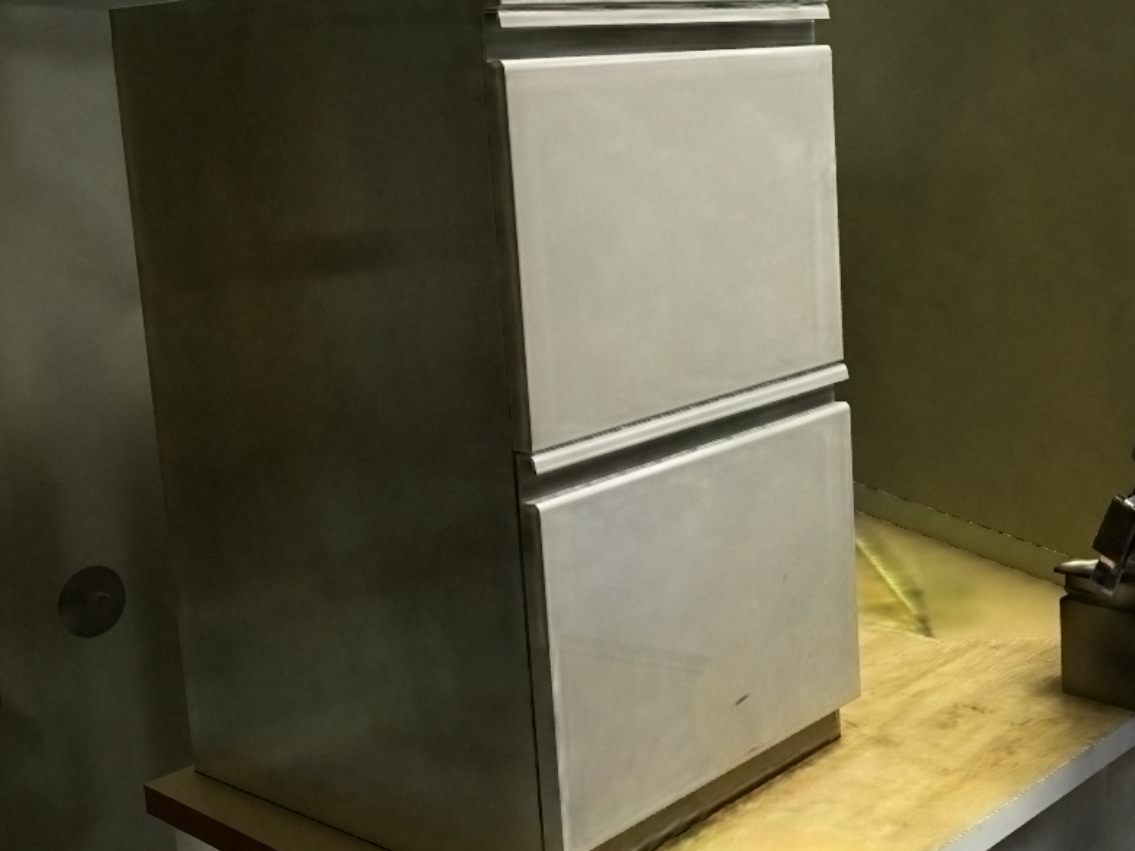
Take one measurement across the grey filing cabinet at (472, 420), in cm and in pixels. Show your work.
Physical size ~ 59.7 cm
Endpoints: (156, 437), (845, 401)
Size in pixels = sqrt((845 - 156)**2 + (437 - 401)**2) = 690 px
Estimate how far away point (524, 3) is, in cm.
109.6
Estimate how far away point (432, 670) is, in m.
1.244
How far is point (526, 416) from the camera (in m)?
1.130
